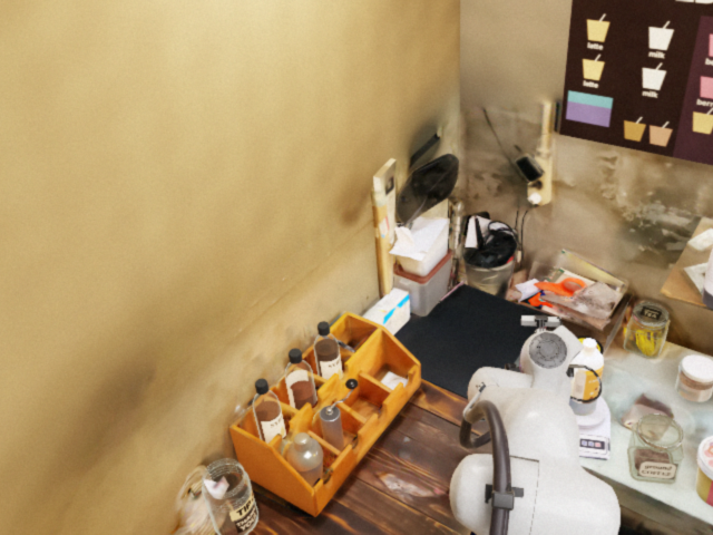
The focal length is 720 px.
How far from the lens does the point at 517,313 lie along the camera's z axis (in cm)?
212.2

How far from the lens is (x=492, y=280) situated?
222.6 centimetres

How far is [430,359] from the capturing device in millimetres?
2000

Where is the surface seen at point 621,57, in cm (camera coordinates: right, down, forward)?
(65.5, -51.9, 178.9)

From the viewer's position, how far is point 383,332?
6.118ft

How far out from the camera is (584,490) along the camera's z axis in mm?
935

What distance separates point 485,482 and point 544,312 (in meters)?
1.22

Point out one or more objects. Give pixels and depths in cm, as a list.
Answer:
- clear glass jar [226, 506]: 152.0 cm

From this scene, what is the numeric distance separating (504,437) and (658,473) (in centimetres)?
97.9

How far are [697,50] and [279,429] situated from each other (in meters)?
1.30

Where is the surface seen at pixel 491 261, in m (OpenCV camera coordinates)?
(0.409, -0.018, 2.182)

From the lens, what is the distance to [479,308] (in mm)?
2155

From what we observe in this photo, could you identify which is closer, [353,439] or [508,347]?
[353,439]

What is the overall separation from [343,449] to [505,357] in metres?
0.57

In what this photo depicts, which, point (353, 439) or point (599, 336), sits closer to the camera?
point (353, 439)

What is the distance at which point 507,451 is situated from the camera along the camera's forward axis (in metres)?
0.94

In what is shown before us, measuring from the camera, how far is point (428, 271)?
6.778 feet

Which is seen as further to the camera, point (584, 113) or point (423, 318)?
point (423, 318)
